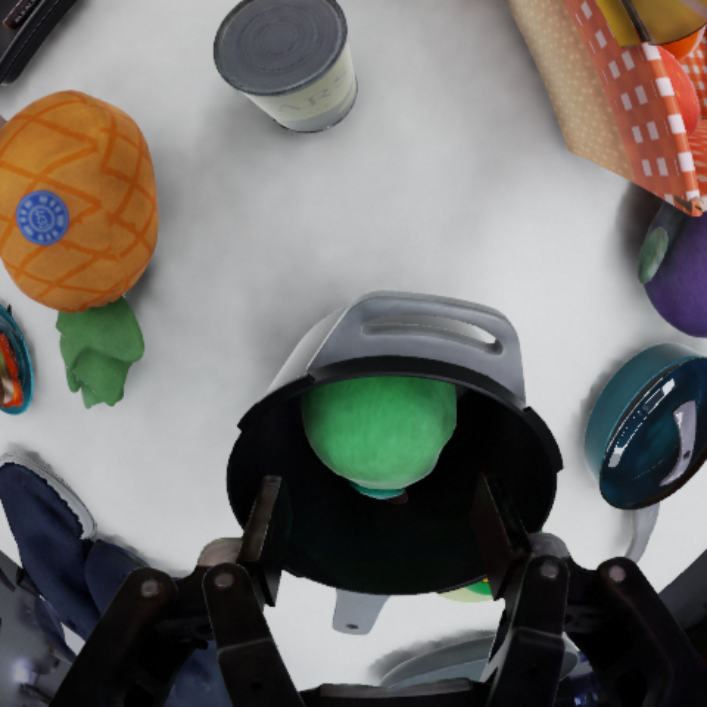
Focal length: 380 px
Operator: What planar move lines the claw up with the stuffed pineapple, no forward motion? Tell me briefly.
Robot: Adjust 10.5 centimeters left and 12.1 centimeters up.
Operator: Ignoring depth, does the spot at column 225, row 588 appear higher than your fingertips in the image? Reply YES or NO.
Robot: NO.
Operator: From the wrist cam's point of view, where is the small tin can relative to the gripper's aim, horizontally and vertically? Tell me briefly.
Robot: 3.6 centimeters left and 14.3 centimeters up should do it.
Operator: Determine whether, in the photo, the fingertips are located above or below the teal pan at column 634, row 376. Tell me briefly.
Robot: In the photo, the fingertips are below the teal pan at column 634, row 376.
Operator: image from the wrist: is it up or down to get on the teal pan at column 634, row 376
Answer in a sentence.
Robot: Shift up, then it points at the teal pan at column 634, row 376.
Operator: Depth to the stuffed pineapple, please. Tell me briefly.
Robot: The camera is 8.4 centimeters from the stuffed pineapple.
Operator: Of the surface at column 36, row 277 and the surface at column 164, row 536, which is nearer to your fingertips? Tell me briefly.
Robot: It's the surface at column 36, row 277.
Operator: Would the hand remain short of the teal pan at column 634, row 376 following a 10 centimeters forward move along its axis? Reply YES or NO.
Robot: NO.
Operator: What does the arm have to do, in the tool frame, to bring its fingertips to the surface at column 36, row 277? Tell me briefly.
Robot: Go 13.2 centimeters left, 7.7 centimeters up and 0.9 centimeters forward.
